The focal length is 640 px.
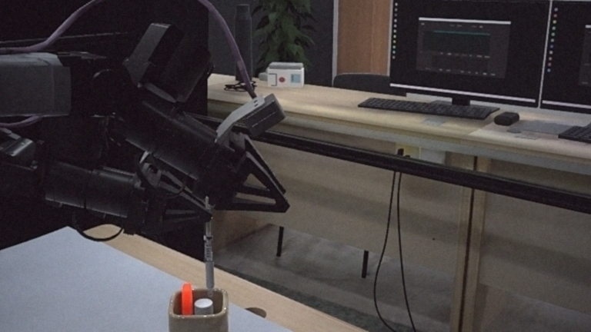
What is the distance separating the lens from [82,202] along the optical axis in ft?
2.59

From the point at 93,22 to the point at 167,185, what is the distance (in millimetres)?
1880

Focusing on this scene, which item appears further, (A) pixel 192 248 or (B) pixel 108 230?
(A) pixel 192 248

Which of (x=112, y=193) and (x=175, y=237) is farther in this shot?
(x=175, y=237)

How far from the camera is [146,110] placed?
2.163ft

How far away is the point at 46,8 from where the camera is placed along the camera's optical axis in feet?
7.63

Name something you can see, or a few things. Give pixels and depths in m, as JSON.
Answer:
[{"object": "clear pen", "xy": [208, 254], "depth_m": 0.845}]

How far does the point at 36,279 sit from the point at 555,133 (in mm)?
1473

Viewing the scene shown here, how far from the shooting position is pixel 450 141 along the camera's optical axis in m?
1.86

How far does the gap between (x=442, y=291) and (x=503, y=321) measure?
0.932 feet

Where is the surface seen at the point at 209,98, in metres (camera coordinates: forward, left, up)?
(2.394, 0.323, 0.254)

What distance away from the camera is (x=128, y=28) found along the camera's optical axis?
2244 mm

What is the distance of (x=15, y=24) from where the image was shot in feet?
7.34

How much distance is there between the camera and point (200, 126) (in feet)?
2.25

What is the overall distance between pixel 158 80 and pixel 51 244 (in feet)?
2.66

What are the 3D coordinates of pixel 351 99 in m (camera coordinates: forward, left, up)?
(2.399, -0.211, 0.251)

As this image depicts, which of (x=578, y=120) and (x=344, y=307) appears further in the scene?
(x=344, y=307)

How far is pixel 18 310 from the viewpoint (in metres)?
1.08
